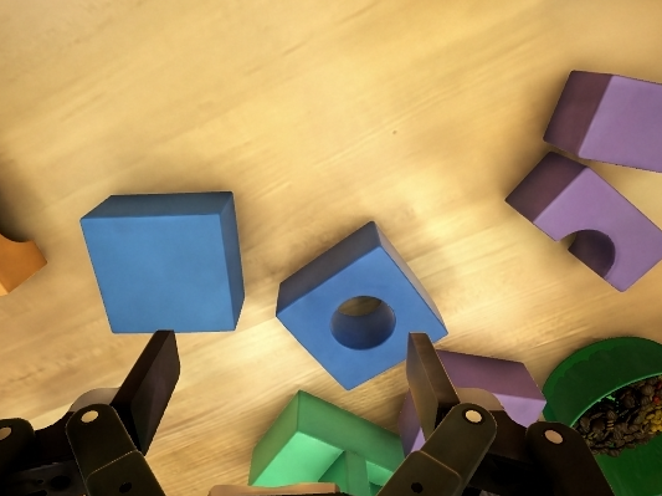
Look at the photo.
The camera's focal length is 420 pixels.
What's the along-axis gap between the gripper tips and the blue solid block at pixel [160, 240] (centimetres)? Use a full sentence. To be level with the blue solid block at pixel [160, 240], the gripper must still advance 6.7cm.
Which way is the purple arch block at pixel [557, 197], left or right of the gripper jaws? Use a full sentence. To bring the tool in line with the purple arch block at pixel [557, 197], nudge it right.
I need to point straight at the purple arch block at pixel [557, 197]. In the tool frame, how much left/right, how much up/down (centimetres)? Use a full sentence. To line the gripper up with the purple arch block at pixel [557, 197] in its own frame, it should move 13.2cm right and 3.3cm up.
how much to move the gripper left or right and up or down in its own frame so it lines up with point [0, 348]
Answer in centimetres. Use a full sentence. The sideways and vertical offset from the gripper's axis to point [0, 348] is 21.9cm left and 9.2cm down.
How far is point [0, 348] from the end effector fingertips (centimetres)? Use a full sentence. From the end effector fingertips to point [0, 348] it is 26.0cm.
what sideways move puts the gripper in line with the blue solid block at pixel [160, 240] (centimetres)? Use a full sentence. Seen from the wrist camera, the blue solid block at pixel [160, 240] is offset from the fingertips by 7.5cm left.
